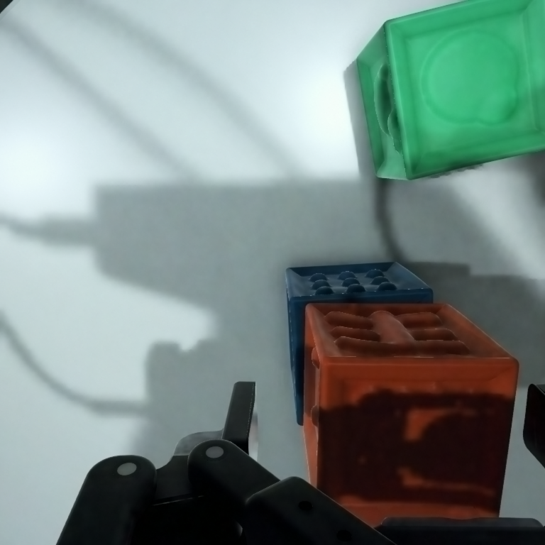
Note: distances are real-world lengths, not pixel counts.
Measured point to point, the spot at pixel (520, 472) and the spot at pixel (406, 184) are 165 mm apart.
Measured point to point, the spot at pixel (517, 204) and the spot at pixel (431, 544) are 182 mm apart.
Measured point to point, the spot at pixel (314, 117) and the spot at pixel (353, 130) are 19 mm apart.
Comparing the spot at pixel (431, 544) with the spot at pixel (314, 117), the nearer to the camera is the spot at pixel (431, 544).
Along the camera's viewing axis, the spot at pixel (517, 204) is 223 mm out.
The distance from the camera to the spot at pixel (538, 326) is 236 mm.
